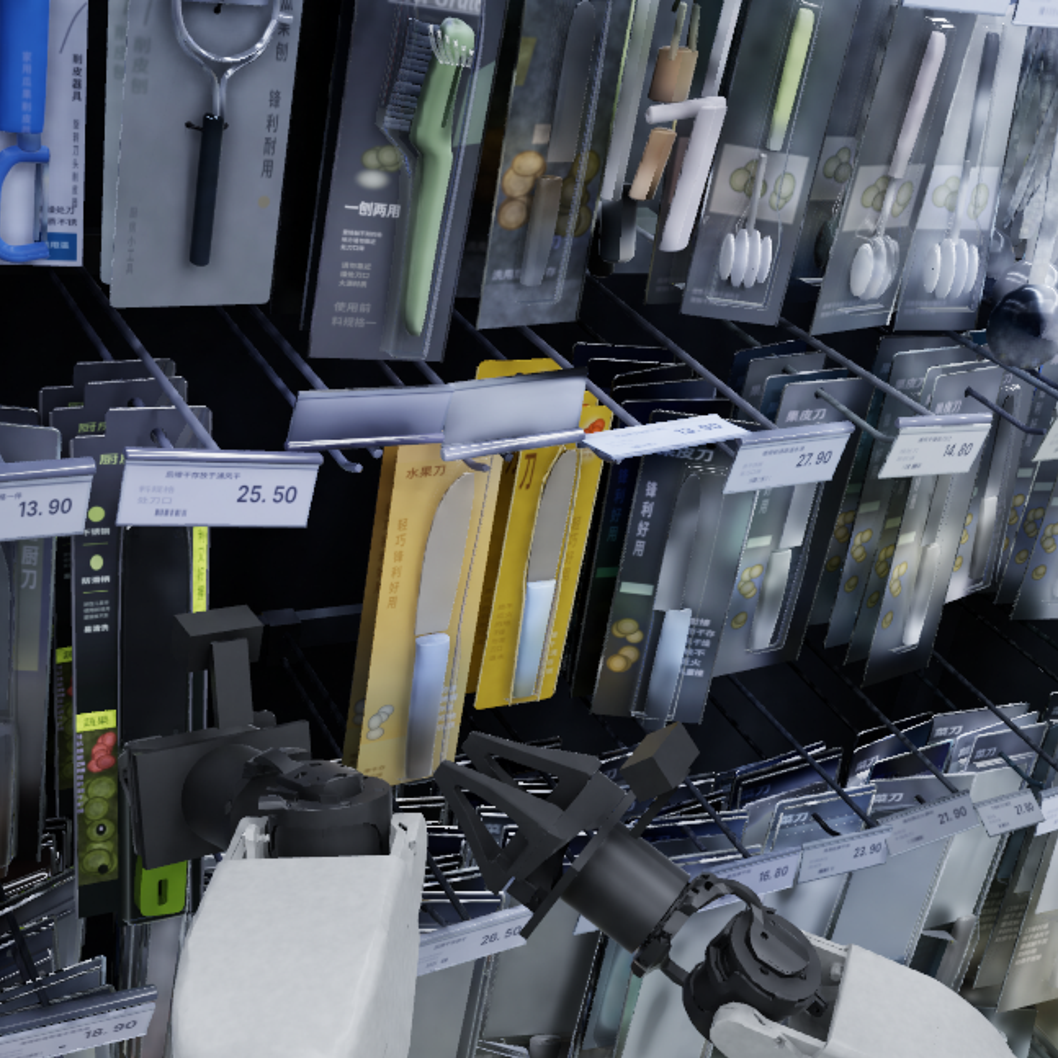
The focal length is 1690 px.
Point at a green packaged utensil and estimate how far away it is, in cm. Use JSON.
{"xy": [416, 67], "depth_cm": 90.6}
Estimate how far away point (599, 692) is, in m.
1.26
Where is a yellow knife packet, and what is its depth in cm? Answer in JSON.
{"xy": [540, 617], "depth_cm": 117.6}
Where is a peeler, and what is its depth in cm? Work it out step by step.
Location: (210, 59)
Opposite edges: (119, 148), (284, 158)
Apparent size = √((284 − 119)² + (158 − 148)²) = 165 px
Physical size ≈ 9.0 cm
Distance from the camera = focal length × physical size ÷ apparent size = 1690 × 9.0 ÷ 165 = 92.2 cm
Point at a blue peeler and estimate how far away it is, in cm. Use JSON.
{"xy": [30, 82], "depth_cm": 86.6}
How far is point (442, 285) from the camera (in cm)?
100.9
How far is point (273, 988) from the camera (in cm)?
73.0
